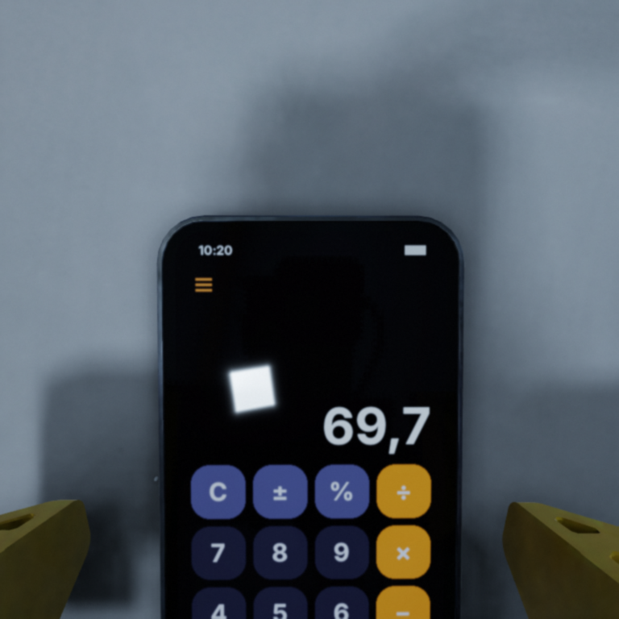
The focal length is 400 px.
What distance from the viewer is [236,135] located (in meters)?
0.107

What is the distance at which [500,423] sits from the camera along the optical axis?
10.9cm

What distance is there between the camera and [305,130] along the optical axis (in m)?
0.107

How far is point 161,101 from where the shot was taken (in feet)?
0.348

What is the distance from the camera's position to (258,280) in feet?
0.318

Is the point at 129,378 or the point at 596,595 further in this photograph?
the point at 129,378

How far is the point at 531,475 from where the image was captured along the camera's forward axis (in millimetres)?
110

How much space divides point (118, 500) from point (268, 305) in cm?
6.9

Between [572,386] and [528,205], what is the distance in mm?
51

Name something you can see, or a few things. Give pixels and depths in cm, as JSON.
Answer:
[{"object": "black smartphone", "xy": [326, 445], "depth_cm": 9.8}]

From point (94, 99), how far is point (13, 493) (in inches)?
4.28

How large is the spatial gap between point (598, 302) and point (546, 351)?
0.064 feet

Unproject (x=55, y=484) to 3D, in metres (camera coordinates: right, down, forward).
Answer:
(-0.069, 0.048, 0.109)

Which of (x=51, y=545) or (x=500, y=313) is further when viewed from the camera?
(x=500, y=313)

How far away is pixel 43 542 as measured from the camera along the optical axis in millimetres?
77

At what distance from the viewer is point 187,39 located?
0.106m

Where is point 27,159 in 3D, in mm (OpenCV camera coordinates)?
(-75, -40, 106)
